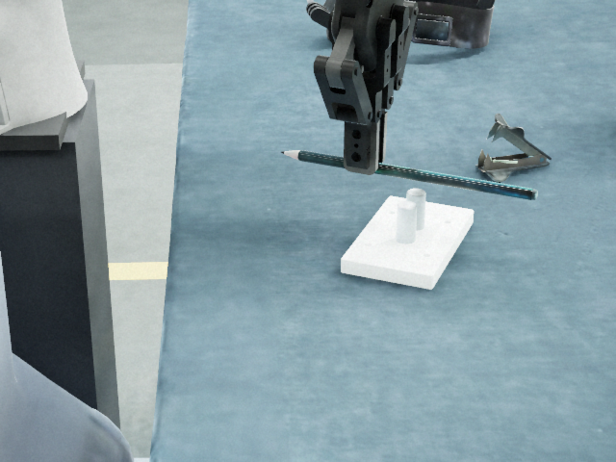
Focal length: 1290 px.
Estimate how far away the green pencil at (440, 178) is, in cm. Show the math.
Physical size ~ 10.4 cm
Edge pixels: (378, 168), (537, 195)
Size in pixels = sqrt((537 - 378)**2 + (195 - 168)**2) = 161 px
Depth = focal length * physical size / size in pixels = 1290 * 10.4 / 161 = 83.3 cm
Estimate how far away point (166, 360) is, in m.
0.72
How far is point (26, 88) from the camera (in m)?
0.99
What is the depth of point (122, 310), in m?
2.27
